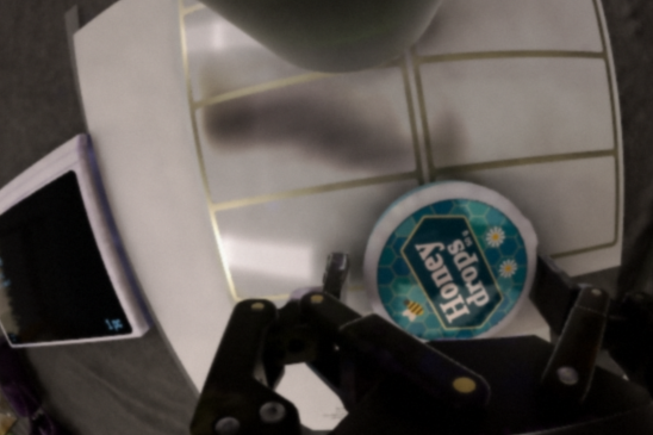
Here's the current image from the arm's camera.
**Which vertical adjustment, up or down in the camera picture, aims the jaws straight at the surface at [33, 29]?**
Up

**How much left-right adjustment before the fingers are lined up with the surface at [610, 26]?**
94 mm right

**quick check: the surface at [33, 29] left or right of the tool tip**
Left

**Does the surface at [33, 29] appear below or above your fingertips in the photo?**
Above

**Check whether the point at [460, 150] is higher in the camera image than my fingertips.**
Yes

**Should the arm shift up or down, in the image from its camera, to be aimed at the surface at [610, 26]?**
Up

